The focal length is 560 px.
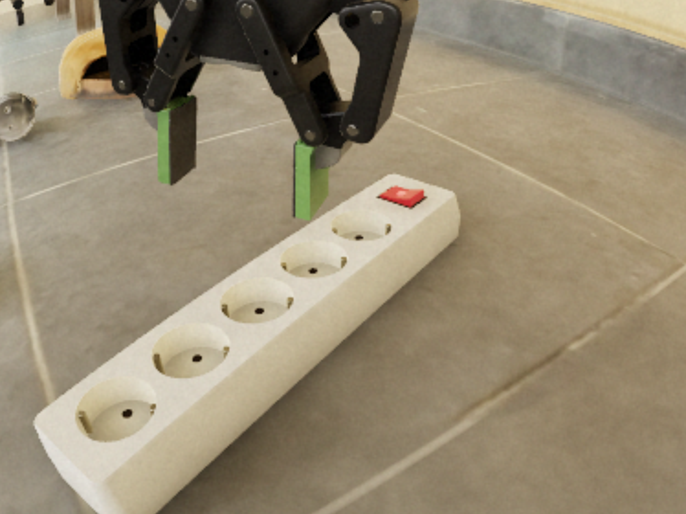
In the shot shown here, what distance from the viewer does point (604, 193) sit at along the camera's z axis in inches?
17.46

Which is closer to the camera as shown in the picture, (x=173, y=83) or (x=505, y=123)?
(x=173, y=83)

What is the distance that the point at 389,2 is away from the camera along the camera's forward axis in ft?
0.594

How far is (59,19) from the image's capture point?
1.502 metres

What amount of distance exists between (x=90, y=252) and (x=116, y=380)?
0.586 feet

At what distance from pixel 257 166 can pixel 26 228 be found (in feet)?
0.677

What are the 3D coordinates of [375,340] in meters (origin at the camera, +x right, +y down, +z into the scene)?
(0.017, 0.044, 0.293)

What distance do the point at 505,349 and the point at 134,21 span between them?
0.834ft

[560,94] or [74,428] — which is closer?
[74,428]

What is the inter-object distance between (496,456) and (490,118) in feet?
1.480

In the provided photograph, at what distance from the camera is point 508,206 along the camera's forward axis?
0.419 meters

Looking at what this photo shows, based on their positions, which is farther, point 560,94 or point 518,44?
point 518,44

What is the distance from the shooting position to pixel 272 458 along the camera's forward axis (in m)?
0.231

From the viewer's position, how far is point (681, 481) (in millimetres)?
204

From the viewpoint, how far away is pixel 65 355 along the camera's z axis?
28.6cm

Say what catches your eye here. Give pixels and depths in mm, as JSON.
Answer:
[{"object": "white power strip", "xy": [193, 391], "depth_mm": 218}, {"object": "silver metal fitting", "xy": [10, 116], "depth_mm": 571}]

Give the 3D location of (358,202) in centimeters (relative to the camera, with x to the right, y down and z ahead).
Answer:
(1.0, -3.4, 34.8)

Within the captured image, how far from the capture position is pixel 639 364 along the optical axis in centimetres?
27.0
